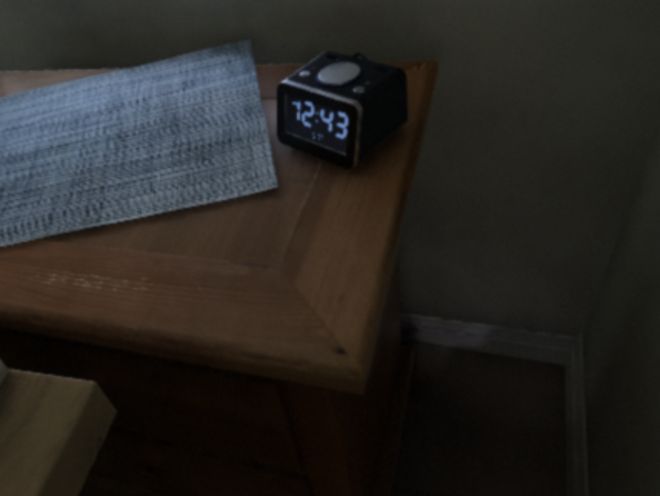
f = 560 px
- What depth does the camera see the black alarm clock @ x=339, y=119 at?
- Roughly 49.7 cm.
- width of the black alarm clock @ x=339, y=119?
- I'd put it at 12.4 cm.
